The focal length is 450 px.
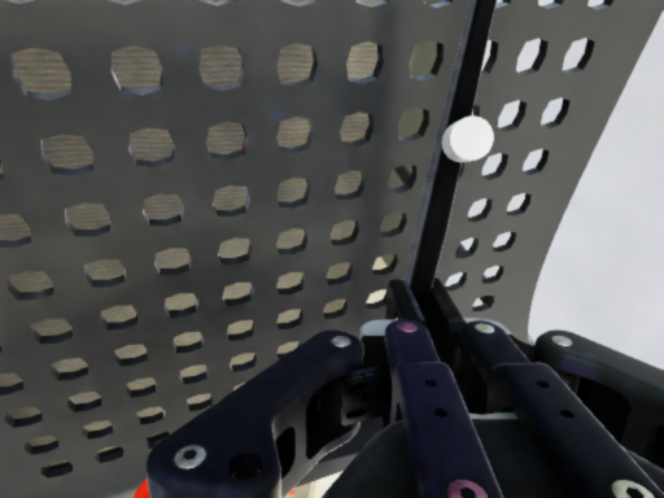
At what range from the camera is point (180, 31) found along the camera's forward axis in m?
0.117

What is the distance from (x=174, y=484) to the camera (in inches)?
2.87

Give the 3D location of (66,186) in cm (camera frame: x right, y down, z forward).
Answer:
(-7.7, -1.8, 13.1)

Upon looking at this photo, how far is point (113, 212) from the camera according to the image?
0.462ft

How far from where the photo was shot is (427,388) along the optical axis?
90 millimetres

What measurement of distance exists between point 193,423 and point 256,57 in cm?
9.8

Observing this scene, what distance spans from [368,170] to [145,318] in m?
0.102

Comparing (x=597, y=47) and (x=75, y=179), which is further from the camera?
(x=597, y=47)

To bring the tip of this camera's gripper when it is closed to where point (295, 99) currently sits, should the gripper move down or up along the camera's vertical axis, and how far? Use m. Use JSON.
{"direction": "up", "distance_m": 0.066}

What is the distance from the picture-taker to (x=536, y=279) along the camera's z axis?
251mm

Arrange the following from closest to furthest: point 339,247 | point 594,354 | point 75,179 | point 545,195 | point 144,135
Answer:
point 594,354 < point 75,179 < point 339,247 < point 545,195 < point 144,135

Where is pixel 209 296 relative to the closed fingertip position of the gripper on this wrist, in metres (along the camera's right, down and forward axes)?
(-0.078, -0.001, 0.009)

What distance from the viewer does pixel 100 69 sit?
0.380ft

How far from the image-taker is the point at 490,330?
120 mm

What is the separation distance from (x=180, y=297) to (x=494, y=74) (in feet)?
2.200

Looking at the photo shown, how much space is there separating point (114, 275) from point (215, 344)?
1.807 ft

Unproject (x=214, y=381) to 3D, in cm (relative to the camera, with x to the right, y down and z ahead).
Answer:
(-5.5, 6.2, 21.0)

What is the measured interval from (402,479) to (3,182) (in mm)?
127

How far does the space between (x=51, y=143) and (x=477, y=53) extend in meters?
0.568

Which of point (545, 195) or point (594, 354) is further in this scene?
point (545, 195)

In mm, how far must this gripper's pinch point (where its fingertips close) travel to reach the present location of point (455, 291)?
78

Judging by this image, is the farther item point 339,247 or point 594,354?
point 339,247

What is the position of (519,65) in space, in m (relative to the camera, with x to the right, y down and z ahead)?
(0.177, -0.174, 0.425)

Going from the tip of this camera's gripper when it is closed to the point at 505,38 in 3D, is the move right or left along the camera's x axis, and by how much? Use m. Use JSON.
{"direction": "right", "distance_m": 0.030}

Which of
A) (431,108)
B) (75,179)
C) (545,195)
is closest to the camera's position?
(75,179)

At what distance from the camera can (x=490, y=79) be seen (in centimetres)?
16.2

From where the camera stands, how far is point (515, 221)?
0.712ft
